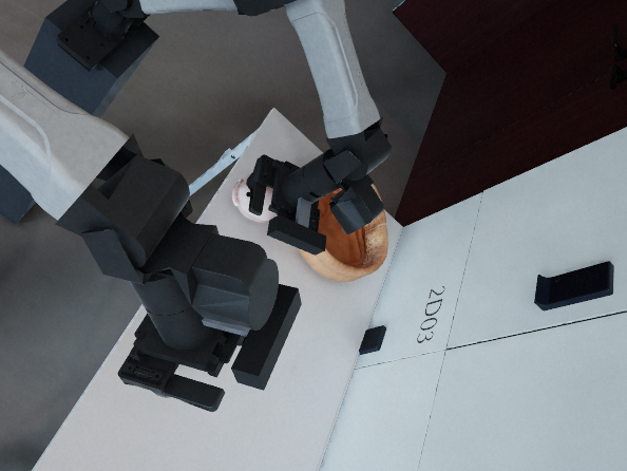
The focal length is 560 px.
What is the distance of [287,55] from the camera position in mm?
2390

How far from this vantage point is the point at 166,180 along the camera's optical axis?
1.351ft

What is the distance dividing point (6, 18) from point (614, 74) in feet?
6.192

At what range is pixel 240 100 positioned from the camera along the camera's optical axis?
7.017 ft

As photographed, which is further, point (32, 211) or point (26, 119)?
point (32, 211)

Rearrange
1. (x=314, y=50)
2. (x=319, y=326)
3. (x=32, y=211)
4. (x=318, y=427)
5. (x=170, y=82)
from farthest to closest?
(x=170, y=82) > (x=32, y=211) > (x=319, y=326) > (x=318, y=427) > (x=314, y=50)

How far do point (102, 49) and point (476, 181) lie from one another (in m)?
1.564

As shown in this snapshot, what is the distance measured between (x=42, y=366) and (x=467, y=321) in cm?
108.6

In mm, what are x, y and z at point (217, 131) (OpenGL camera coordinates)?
(-344, 375, -2025)

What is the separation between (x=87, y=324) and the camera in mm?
1533

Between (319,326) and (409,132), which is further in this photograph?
(409,132)

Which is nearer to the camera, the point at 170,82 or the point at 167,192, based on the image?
the point at 167,192

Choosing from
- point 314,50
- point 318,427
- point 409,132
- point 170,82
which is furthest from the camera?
point 409,132

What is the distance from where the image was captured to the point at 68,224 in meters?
0.402

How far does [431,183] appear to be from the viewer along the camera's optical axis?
242.7 cm

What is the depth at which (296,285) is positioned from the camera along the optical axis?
1.044m

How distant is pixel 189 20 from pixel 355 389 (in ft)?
5.327

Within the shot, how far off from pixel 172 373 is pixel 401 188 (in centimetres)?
216.0

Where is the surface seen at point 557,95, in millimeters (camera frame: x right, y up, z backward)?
(916, 524, -2105)

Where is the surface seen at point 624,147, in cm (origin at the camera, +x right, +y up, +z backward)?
(50.0, 14.2, -90.4)

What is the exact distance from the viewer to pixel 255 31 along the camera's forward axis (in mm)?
2316

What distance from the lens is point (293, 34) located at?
8.070ft

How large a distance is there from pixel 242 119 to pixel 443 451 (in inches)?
62.46
